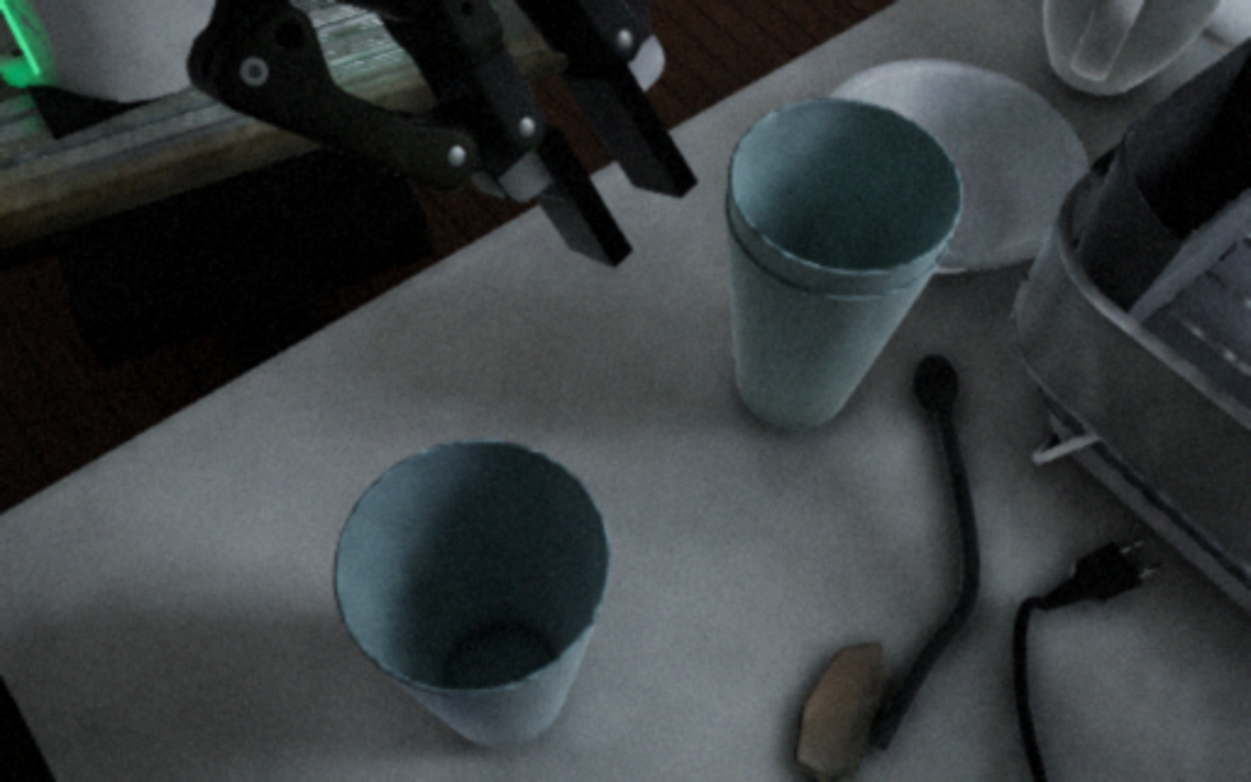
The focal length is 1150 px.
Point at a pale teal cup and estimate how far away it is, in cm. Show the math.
Location: (846, 189)
Opposite edges: (728, 196), (962, 196)
Span in pixels = 962 - 728 = 234 px
Actual span ≈ 8.9 cm
Distance = focal length * actual span / span in pixels = 1150 * 8.9 / 234 = 43.7 cm
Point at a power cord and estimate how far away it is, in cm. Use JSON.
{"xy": [1088, 575], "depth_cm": 49.2}
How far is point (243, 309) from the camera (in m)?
0.99
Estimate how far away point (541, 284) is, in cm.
58.3
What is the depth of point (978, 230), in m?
0.60
